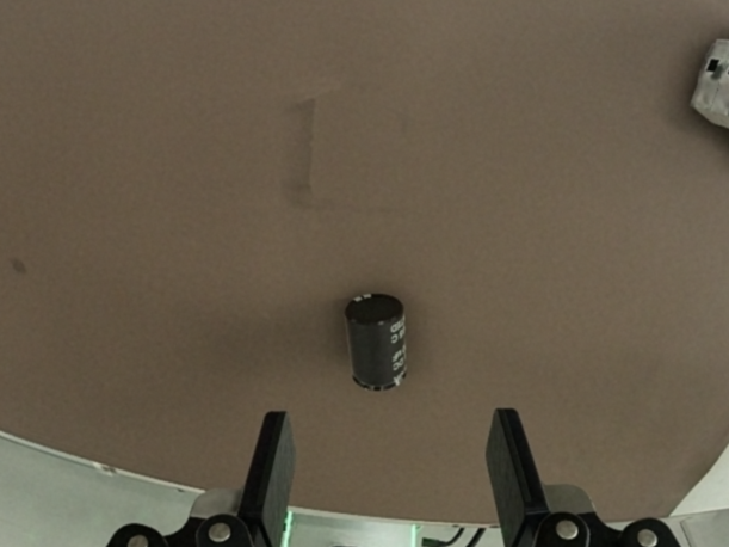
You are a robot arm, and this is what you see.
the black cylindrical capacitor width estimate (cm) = 2.9
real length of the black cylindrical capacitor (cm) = 5.2
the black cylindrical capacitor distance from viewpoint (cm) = 21.9
